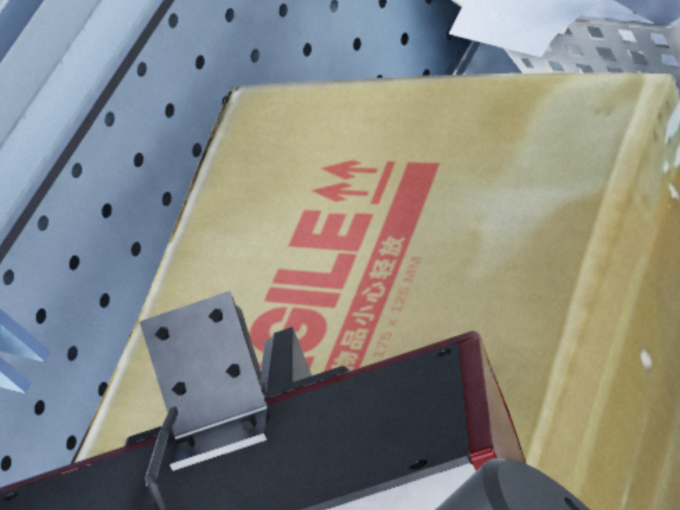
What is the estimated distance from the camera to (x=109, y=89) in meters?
0.360

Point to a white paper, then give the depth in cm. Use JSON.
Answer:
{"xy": [504, 20], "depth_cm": 86.9}

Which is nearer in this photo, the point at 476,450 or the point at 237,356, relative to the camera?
the point at 476,450

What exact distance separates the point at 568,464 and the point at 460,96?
0.155 metres

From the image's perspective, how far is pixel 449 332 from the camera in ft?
2.330

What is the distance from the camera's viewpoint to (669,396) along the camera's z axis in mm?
747

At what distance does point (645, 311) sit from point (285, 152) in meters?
0.150

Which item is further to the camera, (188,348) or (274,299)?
(274,299)

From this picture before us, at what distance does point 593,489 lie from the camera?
69.6cm

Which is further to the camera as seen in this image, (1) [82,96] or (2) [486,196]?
(2) [486,196]

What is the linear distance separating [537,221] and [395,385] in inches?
6.39

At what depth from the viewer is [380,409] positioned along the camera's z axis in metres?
0.565

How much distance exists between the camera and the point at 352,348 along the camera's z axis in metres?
0.723

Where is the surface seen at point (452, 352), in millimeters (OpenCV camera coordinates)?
(31, 27, 584)

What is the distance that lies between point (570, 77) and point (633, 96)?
0.027 meters

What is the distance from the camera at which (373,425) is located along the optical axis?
55.6cm

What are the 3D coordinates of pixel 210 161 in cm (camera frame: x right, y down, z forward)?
(-4.9, -3.5, 80.4)

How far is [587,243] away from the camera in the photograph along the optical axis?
70.9cm
